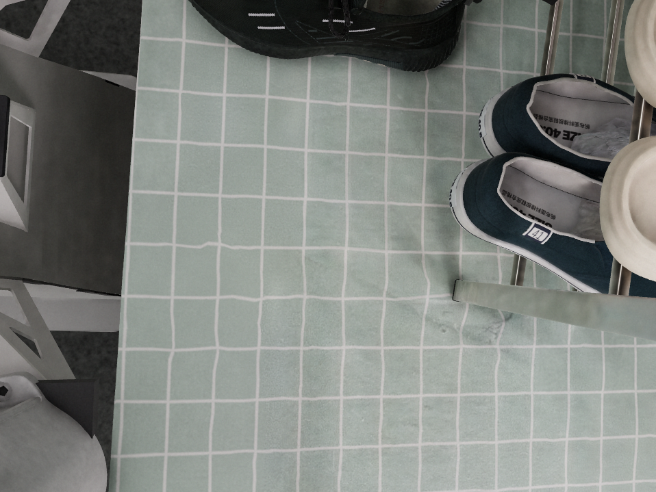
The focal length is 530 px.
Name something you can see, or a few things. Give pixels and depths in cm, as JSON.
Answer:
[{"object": "black shoe", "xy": [315, 11], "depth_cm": 45.1}]

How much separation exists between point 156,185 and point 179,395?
19.3cm

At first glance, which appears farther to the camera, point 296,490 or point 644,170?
point 296,490

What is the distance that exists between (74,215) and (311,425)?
467mm

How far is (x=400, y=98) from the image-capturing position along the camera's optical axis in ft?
1.709

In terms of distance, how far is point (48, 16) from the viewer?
0.615 metres

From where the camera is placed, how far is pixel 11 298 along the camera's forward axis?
1073 mm

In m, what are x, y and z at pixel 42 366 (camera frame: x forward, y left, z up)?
(0.527, 0.269, -0.114)

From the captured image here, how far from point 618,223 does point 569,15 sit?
14.20 inches

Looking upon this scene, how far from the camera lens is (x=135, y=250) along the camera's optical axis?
0.494 metres

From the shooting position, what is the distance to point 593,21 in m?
0.544

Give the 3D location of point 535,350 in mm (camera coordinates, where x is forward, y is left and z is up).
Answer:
(528, -213, -107)

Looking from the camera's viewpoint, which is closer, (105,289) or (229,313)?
(229,313)

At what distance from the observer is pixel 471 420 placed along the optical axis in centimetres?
52.1

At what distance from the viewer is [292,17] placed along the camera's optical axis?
0.459 meters

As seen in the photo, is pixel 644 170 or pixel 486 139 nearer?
pixel 644 170

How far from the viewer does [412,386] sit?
20.36 inches

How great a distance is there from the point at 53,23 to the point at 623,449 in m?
0.787
